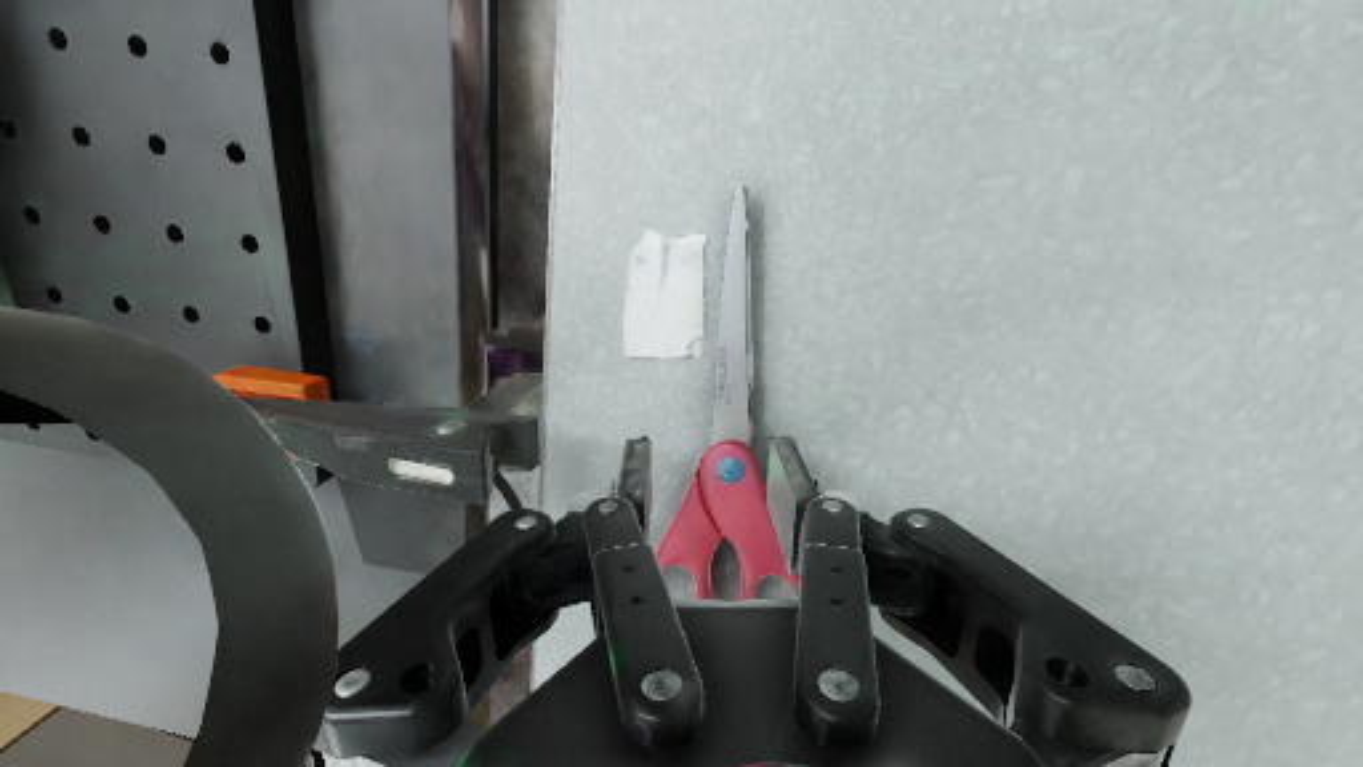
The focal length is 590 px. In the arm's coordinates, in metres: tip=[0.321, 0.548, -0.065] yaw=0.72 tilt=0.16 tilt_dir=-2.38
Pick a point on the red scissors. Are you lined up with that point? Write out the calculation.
Red scissors: at (722, 472)
Where the gripper would land: (712, 456)
Gap right in the image ≈ 0.004 m
Gap up in the image ≈ -0.005 m
Image right, in the arm's axes = (cos(yaw), sin(yaw)) = (cos(0.72), sin(0.72)) = (0.752, 0.659)
Image up, in the arm's axes = (-sin(yaw), cos(yaw)) = (-0.659, 0.752)
Move = gap right × image right + gap up × image up = 0.004 × (0.752, 0.659) + (-0.005) × (-0.659, 0.752) = (0.006, -0.001) m
Target = tip + move = (0.321, 0.548) + (0.006, -0.001) = (0.327, 0.547) m
Length of the move = √(0.006² + (-0.001)²) = 0.006 m
Lined up (within 0.02 m)? 0.006 < 0.02, so yes
